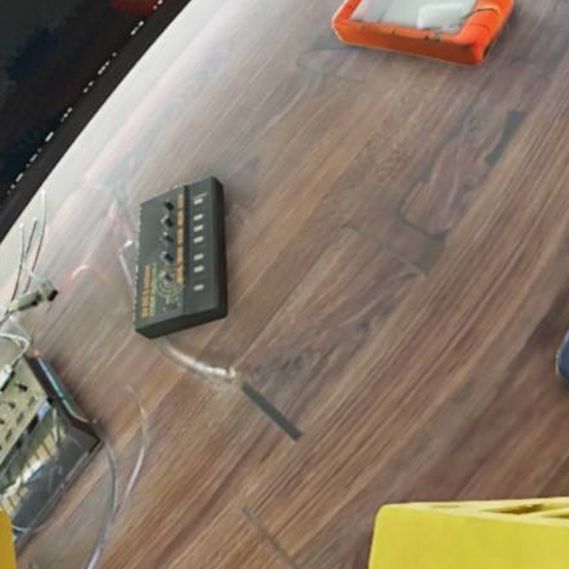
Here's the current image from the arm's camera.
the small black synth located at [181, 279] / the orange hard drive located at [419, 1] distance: 0.278 m
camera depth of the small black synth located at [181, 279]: 0.376 m
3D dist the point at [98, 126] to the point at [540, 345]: 0.474 m
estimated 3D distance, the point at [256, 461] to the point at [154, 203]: 0.217 m
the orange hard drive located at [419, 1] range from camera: 0.387 m
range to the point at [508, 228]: 0.307 m
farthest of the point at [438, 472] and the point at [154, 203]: the point at [154, 203]
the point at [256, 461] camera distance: 0.315 m
